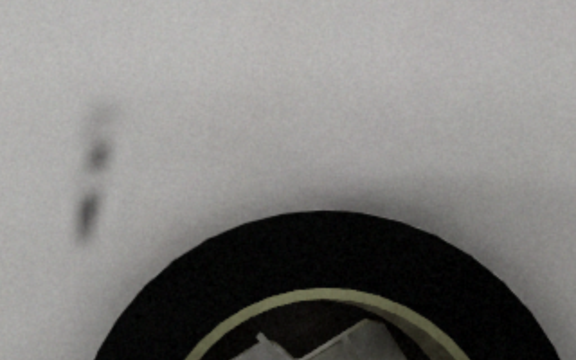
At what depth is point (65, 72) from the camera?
13.7 centimetres

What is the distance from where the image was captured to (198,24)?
139mm

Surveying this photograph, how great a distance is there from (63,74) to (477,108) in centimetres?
5.7

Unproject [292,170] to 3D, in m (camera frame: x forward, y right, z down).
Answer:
(0.137, 0.001, -0.001)

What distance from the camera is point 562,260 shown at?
13.7cm

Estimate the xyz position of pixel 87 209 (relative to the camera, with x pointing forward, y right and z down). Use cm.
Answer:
(13.5, -2.7, 0.4)

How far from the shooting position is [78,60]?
5.40 inches

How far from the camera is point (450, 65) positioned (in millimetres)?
139

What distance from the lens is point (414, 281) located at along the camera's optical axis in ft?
0.373

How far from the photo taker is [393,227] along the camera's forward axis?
114 mm

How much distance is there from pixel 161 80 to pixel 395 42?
3.3 cm

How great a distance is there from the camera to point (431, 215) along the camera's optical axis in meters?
0.137

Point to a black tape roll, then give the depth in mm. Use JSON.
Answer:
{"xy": [427, 288], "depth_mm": 114}
